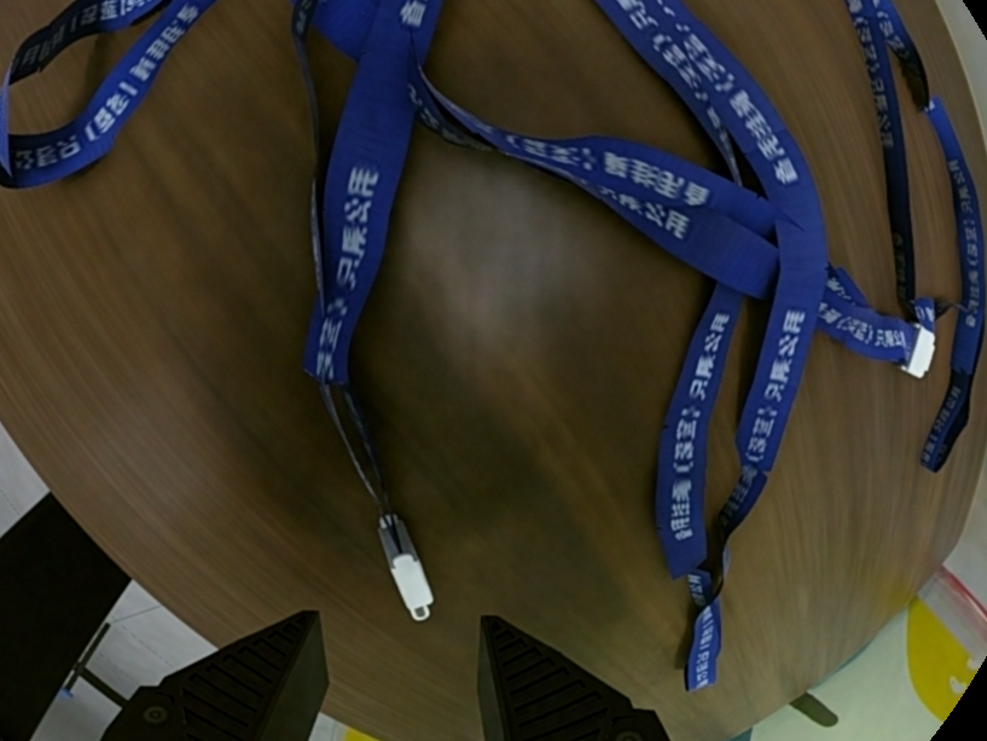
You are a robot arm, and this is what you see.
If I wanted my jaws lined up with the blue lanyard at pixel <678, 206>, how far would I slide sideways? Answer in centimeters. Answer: 8.3 cm right
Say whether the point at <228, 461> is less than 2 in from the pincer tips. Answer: No
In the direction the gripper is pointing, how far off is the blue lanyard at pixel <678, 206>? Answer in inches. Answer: About 0.7 in
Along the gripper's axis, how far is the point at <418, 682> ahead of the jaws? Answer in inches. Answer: About 3.8 in
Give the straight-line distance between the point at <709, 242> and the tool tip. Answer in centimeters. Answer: About 14.8 cm
